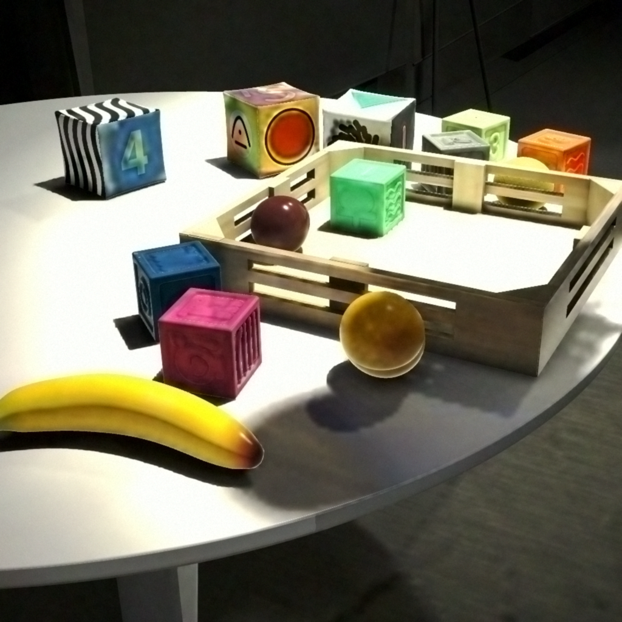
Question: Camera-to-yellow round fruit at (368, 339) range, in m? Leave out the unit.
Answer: 0.630

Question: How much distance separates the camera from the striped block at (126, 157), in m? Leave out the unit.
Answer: 0.991

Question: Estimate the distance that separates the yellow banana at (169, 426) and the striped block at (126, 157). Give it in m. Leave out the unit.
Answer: 0.488

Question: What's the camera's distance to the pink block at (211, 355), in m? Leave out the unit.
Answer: 0.632

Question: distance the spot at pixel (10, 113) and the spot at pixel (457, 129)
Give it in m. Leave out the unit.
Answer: 0.628

